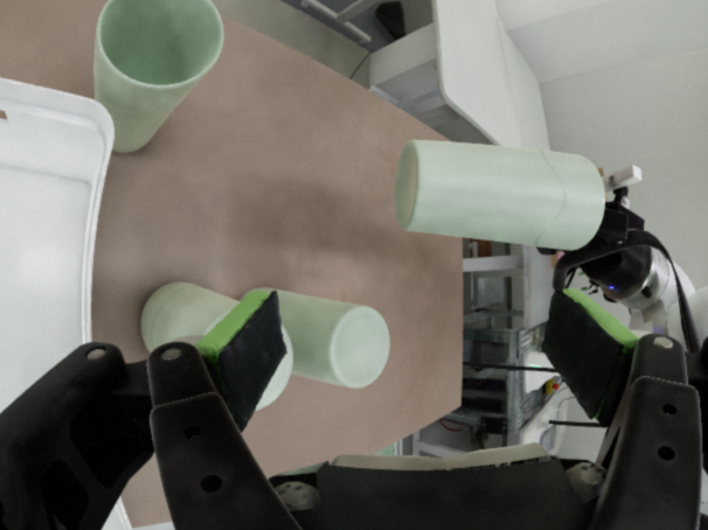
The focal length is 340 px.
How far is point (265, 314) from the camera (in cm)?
8.6
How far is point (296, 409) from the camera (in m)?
0.367
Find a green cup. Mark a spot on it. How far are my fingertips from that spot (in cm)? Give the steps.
Where the fingertips would meet: at (414, 310), depth ≈ 11.3 cm
Green cup: at (432, 182), depth ≈ 21.3 cm
Ahead = object depth - fingertip depth = 21.3 - 11.3 = 10.0 cm
Right of the fingertips ≈ 1.7 cm
Down from the fingertips ≈ -5.9 cm
Straight-line distance = √(ahead² + right² + down²) = √(10.0² + 1.7² + (-5.9)²) = 11.7 cm
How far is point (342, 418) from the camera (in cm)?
42.2
